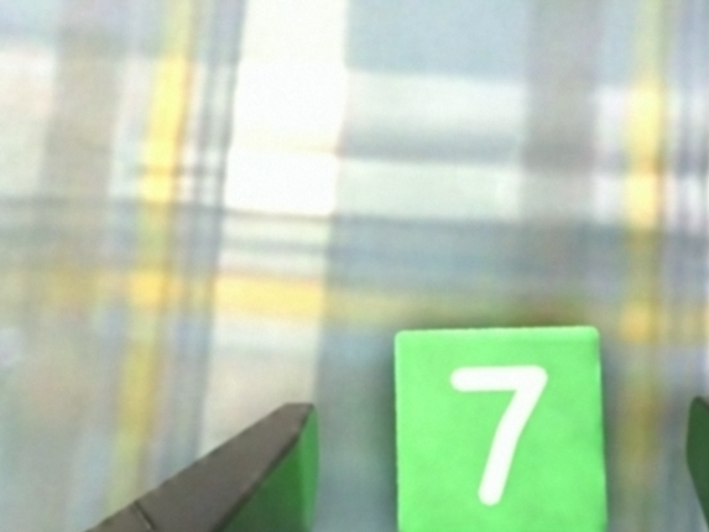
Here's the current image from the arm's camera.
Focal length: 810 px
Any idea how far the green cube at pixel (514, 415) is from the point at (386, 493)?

40 mm

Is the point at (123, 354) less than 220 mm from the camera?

Yes

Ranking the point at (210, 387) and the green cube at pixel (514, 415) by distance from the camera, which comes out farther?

The point at (210, 387)

